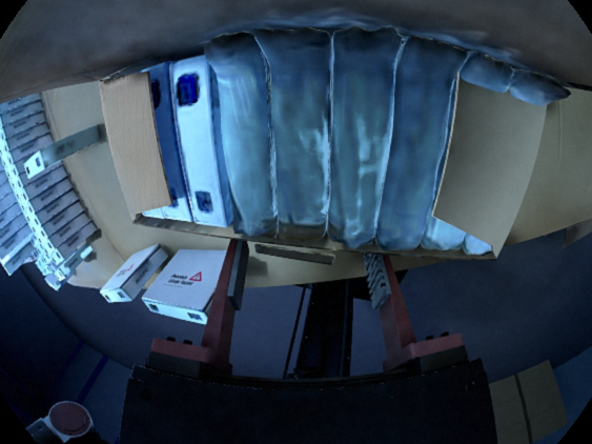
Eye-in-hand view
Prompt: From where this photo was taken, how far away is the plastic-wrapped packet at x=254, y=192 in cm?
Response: 10.4 centimeters

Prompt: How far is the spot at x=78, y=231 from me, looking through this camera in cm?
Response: 26.3 centimeters

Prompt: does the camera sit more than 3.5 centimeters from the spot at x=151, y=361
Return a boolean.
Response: true

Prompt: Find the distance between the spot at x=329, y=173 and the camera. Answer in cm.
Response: 9.4 centimeters

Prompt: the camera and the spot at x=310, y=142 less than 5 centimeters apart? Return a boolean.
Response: false

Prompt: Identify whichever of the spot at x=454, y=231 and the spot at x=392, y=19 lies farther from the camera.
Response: the spot at x=454, y=231

